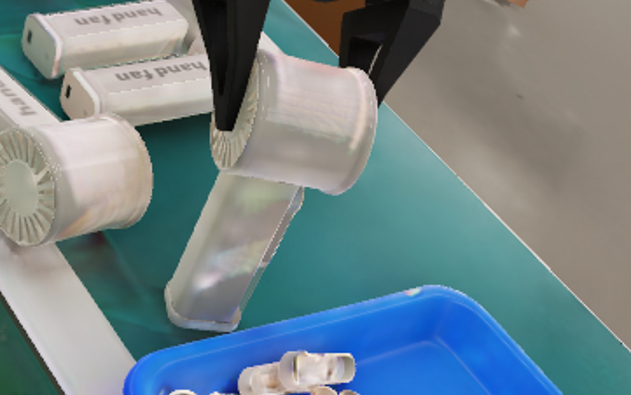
the white fan at <250, 191> camera range (inches) ... 19
farther object (pixel <415, 275> | pixel <124, 240>) ... pixel <415, 275>
depth of pixel <200, 39> (inches) ... 26
depth at pixel <144, 219> (inches) ... 23
more remote of pixel <450, 380> and pixel <7, 170> ... pixel <450, 380>
